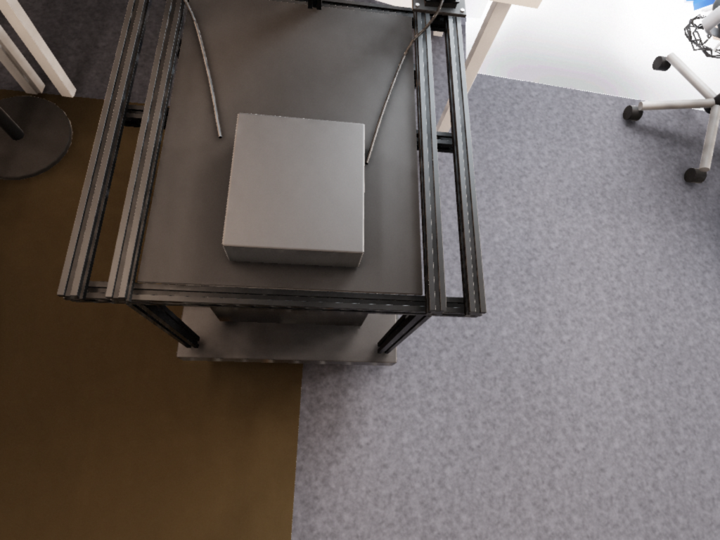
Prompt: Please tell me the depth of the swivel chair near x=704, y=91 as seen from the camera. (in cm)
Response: 190 cm

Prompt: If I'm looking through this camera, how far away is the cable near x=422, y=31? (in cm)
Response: 97 cm

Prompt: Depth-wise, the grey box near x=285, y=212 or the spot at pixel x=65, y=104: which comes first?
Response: The grey box near x=285, y=212

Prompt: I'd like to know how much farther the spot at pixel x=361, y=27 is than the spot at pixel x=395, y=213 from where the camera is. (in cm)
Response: 15 cm

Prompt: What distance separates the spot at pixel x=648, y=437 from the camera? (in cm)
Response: 150 cm

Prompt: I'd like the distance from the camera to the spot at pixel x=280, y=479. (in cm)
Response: 132 cm

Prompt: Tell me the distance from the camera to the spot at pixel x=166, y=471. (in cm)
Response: 129 cm

